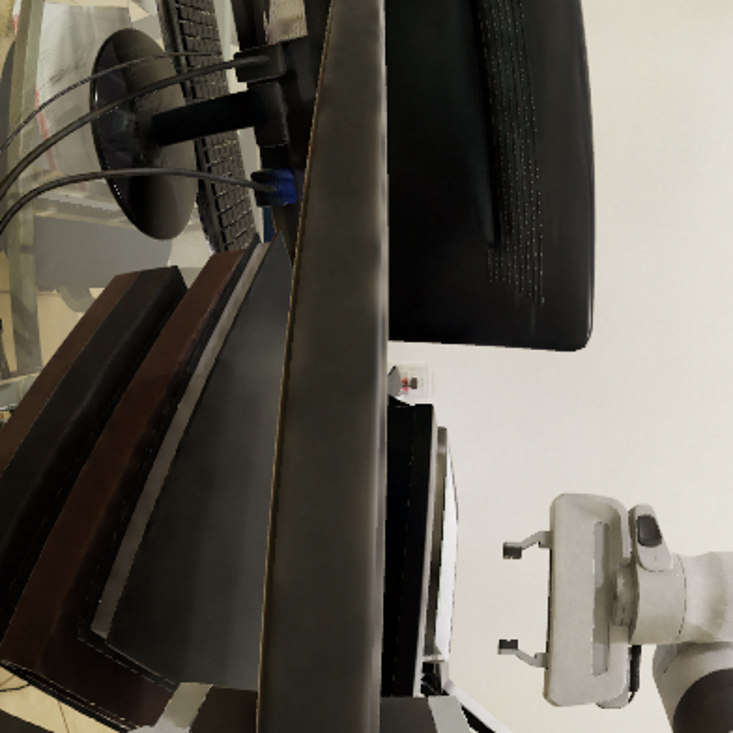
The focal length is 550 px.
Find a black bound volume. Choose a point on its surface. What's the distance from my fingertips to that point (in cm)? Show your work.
Where the fingertips would meet: pixel (317, 725), depth ≈ 8.4 cm
Black bound volume: pixel (318, 531), depth ≈ 6.7 cm
Ahead = object depth − fingertip depth = 6.7 − 8.4 = -1.7 cm
Right of the fingertips ≈ 0.1 cm
Down from the fingertips ≈ -3.6 cm
Straight-line distance = √(ahead² + right² + down²) = √((-1.7)² + 0.1² + (-3.6)²) = 4.0 cm
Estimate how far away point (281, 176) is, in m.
0.444
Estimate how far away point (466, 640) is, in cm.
166.0
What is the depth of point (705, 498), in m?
1.397
